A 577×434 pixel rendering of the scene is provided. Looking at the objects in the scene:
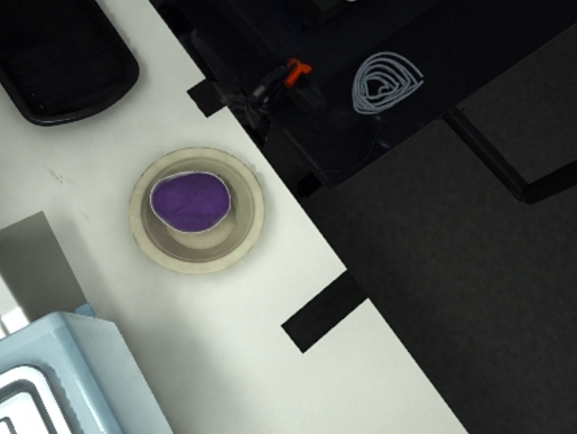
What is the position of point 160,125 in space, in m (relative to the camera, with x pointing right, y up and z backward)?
(-0.168, 0.120, -0.588)

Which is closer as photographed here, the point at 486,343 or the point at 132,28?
the point at 132,28

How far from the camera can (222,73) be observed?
683 millimetres

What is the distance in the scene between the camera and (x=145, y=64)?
0.61 metres

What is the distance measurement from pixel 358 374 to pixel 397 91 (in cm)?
40.7

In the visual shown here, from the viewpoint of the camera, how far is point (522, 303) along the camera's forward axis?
1.46m

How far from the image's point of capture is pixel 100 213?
1.792 feet

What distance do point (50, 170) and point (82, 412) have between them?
0.35 meters

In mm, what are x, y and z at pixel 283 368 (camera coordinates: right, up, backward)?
(-6, -181, -528)

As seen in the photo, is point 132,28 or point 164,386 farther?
point 132,28

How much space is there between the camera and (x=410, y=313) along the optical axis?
4.570 feet

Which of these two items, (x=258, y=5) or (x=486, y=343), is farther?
(x=486, y=343)

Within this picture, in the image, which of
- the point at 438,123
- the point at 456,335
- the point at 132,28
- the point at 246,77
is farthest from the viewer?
the point at 438,123

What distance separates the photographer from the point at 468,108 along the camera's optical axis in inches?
64.14

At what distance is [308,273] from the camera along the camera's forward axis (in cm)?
56.4

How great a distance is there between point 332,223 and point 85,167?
0.97 metres

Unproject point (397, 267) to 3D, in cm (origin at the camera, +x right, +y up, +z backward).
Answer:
(35.2, -16.4, -142.7)

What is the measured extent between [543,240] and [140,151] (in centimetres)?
144.5

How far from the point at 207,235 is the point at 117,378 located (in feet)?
0.72

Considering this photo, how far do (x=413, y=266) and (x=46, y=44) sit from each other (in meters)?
1.18

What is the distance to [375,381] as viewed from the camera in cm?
54.0

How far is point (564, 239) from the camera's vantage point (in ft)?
5.06

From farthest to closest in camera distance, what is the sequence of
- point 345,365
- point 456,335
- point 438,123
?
point 438,123 > point 456,335 > point 345,365
